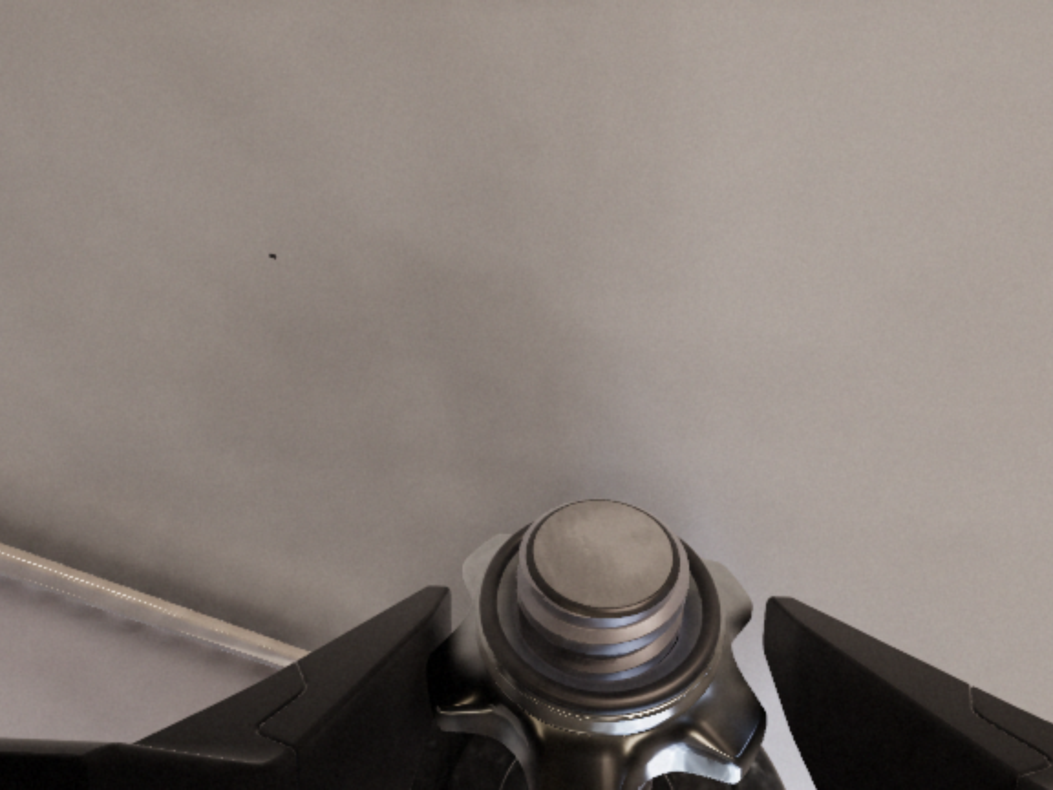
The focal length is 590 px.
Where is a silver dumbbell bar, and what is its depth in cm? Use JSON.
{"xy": [613, 598], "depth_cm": 7.6}
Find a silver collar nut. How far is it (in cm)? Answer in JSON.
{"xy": [525, 692], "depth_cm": 7.7}
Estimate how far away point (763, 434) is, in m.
0.146
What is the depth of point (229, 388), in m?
0.130
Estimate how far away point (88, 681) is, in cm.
15.9
